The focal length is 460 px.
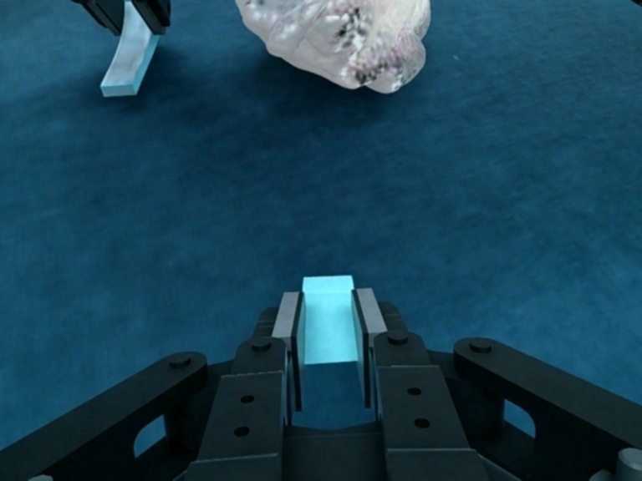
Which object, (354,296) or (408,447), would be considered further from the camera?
(354,296)

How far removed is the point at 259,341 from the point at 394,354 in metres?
0.033

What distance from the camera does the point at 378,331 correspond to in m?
0.119

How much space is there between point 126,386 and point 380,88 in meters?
0.214

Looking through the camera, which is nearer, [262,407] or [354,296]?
[262,407]

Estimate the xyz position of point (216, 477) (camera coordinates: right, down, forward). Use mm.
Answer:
(-14, 31, 60)

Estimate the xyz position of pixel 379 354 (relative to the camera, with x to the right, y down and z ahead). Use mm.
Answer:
(14, 26, 106)

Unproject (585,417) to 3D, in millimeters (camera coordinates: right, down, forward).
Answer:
(46, 31, 80)

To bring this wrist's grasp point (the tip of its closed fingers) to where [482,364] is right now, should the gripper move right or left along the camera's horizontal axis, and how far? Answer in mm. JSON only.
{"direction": "right", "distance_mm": 32}

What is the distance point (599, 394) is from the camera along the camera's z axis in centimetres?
8.6

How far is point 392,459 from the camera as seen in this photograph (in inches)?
2.43

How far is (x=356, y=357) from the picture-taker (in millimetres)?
140

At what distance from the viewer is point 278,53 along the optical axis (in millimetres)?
258

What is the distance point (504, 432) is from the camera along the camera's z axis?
0.106 m

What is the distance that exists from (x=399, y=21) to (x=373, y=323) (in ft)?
0.619

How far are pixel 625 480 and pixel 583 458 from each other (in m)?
0.011

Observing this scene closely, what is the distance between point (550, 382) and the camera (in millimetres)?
91

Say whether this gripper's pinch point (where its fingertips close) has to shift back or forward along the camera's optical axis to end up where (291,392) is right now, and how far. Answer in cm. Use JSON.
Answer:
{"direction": "back", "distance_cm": 3.5}

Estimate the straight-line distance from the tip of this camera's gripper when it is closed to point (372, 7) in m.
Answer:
0.167

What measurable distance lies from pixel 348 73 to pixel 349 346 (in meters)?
0.164

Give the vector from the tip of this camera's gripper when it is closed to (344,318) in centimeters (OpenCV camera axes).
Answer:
(0.5, -0.2, 0.2)

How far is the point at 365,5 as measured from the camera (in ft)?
0.744

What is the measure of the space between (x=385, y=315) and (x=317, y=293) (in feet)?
0.108

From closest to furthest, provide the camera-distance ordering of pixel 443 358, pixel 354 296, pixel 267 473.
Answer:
pixel 267 473
pixel 443 358
pixel 354 296

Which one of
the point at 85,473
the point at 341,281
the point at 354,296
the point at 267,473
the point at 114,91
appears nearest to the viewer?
the point at 267,473

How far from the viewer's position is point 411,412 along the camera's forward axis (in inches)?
2.97

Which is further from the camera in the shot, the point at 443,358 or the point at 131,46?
the point at 131,46
